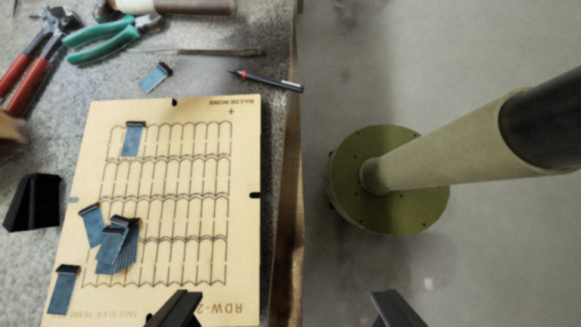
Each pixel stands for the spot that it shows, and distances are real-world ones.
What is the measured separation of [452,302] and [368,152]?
3.579 feet

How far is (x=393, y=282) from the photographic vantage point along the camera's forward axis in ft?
3.616

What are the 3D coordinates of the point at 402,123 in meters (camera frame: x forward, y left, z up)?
(1.312, -0.833, 0.296)

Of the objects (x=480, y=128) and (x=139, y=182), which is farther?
(x=480, y=128)

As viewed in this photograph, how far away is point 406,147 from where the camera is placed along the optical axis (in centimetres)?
55.2

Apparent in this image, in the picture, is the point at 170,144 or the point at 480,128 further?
the point at 480,128

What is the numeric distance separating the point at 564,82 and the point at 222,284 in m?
0.509

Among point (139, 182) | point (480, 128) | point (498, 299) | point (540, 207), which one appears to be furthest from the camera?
point (540, 207)

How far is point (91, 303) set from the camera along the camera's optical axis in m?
0.205

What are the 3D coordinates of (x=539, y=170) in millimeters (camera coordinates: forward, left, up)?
(280, -397, -11)

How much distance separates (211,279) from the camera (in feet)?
0.678

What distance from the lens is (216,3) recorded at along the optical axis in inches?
10.97

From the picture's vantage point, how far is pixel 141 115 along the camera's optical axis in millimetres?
252

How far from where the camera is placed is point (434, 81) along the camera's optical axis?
137.5 cm

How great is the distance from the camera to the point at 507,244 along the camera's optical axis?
1.129m

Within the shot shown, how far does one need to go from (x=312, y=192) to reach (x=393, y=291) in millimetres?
1160

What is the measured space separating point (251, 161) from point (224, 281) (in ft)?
0.478
